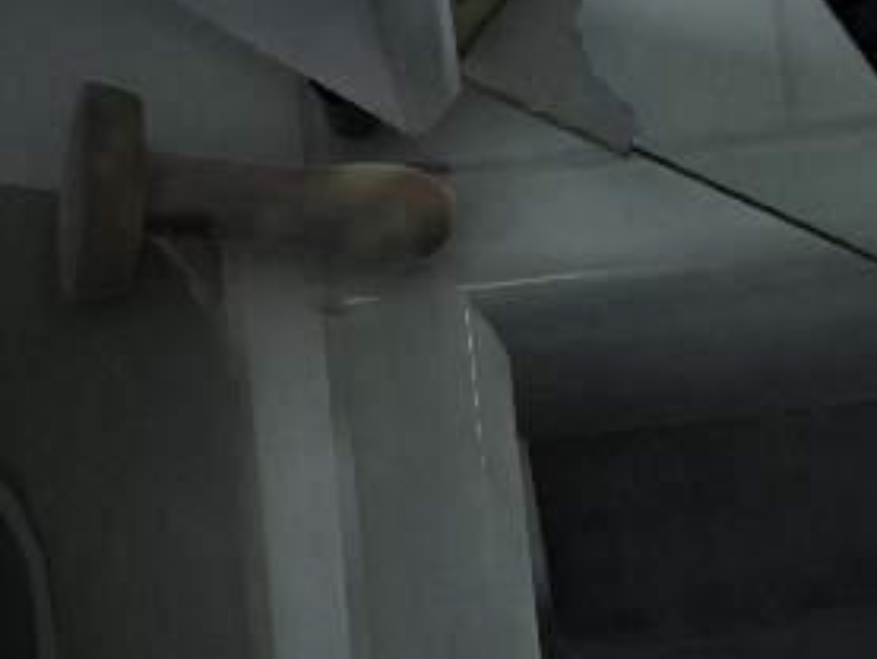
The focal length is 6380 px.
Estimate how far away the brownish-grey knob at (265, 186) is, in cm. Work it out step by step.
Actual span: about 8.7 cm
Endpoints: (60, 186), (442, 186)
Apparent span = 442 - 60 = 382 px
Depth = focal length * actual span / apparent span = 6380 * 8.7 / 382 = 145.3 cm
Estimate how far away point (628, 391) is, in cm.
149.8
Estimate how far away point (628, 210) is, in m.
1.476
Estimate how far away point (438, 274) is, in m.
1.469
